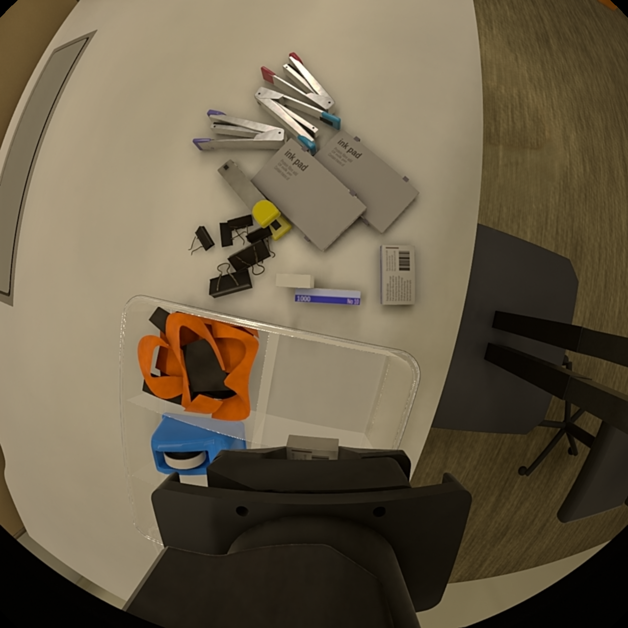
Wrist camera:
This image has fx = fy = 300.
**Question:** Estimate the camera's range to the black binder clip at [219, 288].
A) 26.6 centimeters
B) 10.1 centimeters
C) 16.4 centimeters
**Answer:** A

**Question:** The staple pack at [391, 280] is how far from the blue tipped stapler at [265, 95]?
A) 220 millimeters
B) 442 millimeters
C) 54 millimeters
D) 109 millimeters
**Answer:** A

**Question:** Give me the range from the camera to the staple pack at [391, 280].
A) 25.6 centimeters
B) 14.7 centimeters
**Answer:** A

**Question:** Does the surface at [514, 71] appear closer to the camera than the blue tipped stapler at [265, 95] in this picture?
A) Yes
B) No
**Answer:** B

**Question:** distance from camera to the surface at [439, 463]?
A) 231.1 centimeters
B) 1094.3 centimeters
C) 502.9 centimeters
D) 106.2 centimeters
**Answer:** D

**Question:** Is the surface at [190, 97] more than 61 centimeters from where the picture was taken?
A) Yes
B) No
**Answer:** B

